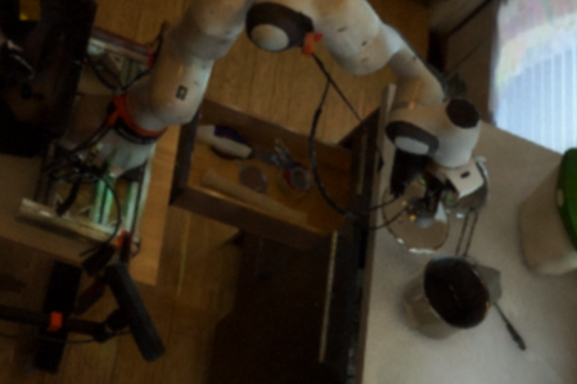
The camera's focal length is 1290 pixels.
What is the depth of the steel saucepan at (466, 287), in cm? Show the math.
True size ≈ 16.2 cm
Edge pixels: (433, 258), (489, 307)
Size in the image = √((489 − 433)² + (307 − 258)²) = 74 px
Depth = focal length × true size ÷ size in the image = 1290 × 16.2 ÷ 74 = 282.4 cm
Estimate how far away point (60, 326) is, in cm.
214.2
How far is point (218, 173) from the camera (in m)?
3.162
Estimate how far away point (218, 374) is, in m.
3.425
